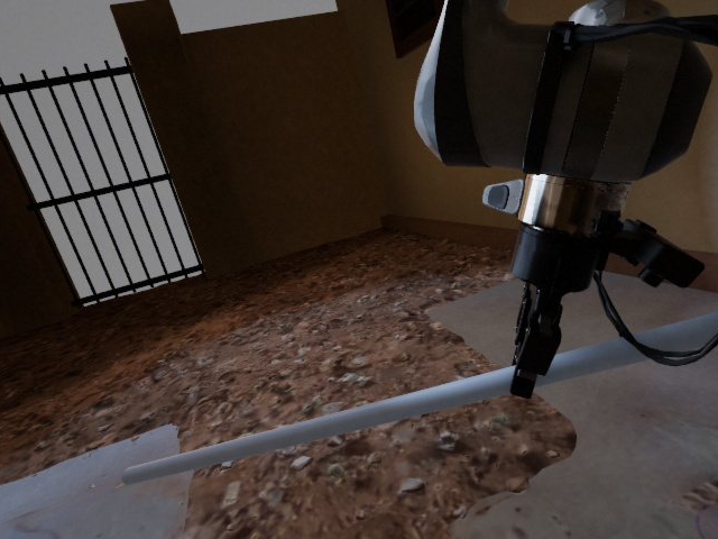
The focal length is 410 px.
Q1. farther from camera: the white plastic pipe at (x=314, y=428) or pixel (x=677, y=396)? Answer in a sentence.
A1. Pixel (x=677, y=396) is further away.

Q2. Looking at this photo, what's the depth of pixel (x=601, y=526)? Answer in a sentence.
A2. The camera is 21.2 inches from pixel (x=601, y=526).

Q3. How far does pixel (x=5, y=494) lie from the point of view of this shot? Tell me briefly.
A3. About 38.6 inches.

